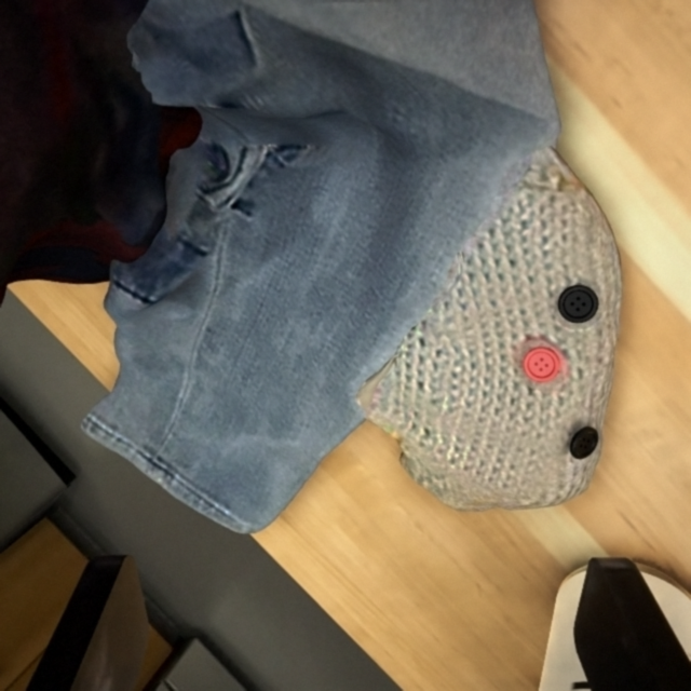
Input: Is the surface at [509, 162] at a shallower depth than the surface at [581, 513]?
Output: yes
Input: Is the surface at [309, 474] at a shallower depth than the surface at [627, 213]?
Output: no
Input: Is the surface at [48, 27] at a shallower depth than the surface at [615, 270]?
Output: yes
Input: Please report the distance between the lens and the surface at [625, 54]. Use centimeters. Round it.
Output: 23
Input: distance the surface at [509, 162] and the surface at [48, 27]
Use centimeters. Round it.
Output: 16
